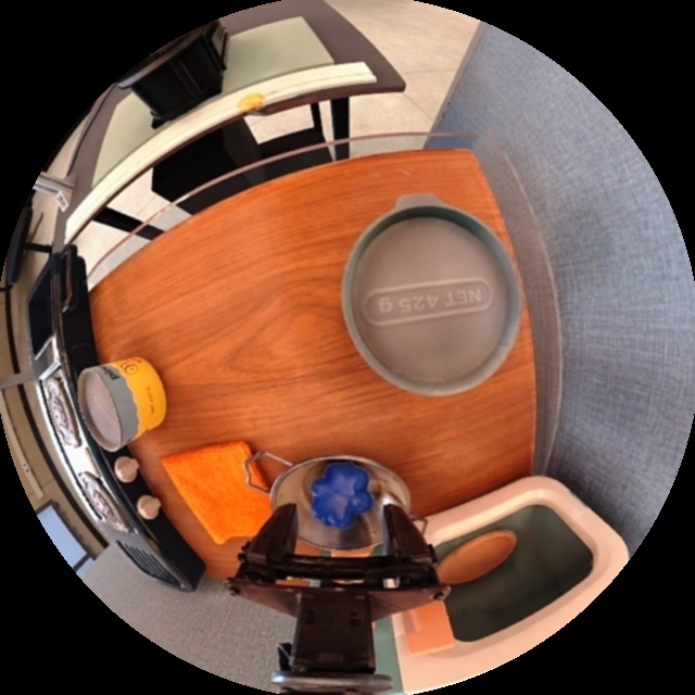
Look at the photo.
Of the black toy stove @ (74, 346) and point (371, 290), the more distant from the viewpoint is the black toy stove @ (74, 346).
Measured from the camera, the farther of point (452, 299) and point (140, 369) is point (140, 369).
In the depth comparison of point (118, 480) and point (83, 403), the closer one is point (83, 403).
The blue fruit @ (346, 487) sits 14 cm from the camera.
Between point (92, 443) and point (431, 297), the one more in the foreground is point (431, 297).
